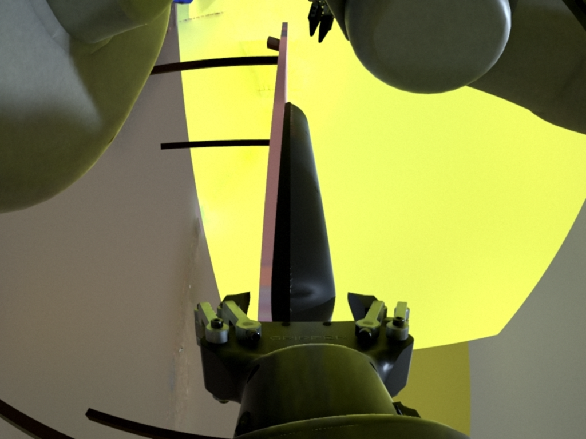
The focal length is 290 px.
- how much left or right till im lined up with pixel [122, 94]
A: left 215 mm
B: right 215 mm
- A: left 215 mm
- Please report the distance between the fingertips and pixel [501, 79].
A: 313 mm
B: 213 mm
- A: 313 mm
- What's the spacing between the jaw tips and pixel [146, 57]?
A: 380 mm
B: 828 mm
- A: 380 mm
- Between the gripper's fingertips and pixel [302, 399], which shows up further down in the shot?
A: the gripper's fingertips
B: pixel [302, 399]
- B: pixel [302, 399]
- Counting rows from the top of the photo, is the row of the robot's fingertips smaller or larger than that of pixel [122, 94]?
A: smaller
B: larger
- B: larger
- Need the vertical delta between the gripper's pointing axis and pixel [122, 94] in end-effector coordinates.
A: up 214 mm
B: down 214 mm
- A: up 214 mm
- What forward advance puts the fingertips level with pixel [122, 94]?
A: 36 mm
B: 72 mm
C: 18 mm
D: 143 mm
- B: 72 mm
